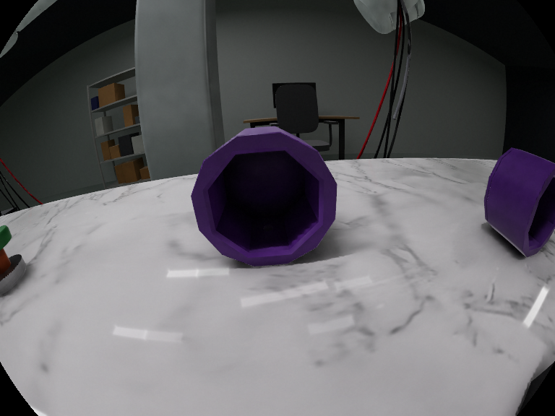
- farther of the surface at (217,230) and the surface at (368,160): the surface at (368,160)
- camera range to the cap near (287,186): 9.2 centimetres
- distance from camera to the surface at (206,9): 21.5 centimetres
- estimated depth of the surface at (365,226): 9.4 centimetres
- measured depth of the surface at (239,396): 3.3 centimetres
